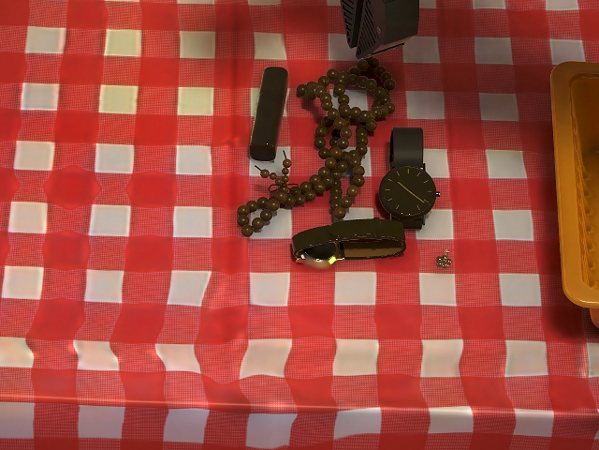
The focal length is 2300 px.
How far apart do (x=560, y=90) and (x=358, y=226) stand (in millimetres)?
162

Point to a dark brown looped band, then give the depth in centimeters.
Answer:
(315, 253), 146.1 centimeters

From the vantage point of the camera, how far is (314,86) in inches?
59.91

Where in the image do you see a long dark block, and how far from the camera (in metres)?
(270, 82), 1.540 metres

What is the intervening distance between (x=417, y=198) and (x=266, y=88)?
13.6 centimetres

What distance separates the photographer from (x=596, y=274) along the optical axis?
1.472 meters

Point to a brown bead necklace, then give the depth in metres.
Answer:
(333, 157), 1.500 metres

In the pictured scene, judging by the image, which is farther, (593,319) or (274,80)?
(274,80)

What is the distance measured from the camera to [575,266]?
1396 mm

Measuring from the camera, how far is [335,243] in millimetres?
1473

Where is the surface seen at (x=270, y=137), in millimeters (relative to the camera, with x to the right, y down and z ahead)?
(-19, -57, 1507)

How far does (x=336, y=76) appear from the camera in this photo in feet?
5.108

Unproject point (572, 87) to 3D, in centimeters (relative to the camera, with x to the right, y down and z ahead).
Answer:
(17.8, -9.0, 150.0)

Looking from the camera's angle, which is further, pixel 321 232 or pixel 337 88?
pixel 337 88

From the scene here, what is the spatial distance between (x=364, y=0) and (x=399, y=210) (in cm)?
13.6

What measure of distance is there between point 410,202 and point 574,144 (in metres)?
0.111

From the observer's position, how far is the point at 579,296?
1.382 metres

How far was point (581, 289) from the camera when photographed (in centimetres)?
138.5

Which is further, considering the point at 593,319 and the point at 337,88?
the point at 337,88

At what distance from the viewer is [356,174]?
149.2 centimetres
